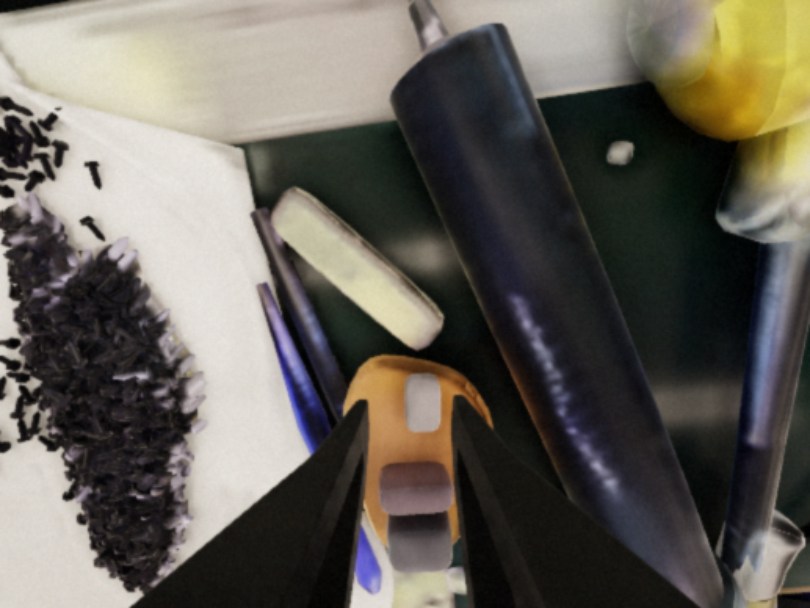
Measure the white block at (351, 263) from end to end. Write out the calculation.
True span: about 7.3 cm
Endpoints: (277, 200), (436, 336)
Apparent span = sqrt((436 - 277)^2 + (336 - 200)^2) = 209 px
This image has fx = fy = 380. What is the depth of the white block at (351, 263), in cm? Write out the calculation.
Distance from the camera = focal length * true span / apparent span = 380 * 7.3 / 209 = 13.3 cm
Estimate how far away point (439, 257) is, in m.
0.139
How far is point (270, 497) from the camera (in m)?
0.065
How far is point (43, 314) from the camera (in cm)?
13.7
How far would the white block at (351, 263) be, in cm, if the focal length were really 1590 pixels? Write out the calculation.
Distance from the camera = focal length * true span / apparent span = 1590 * 7.3 / 209 = 55.5 cm
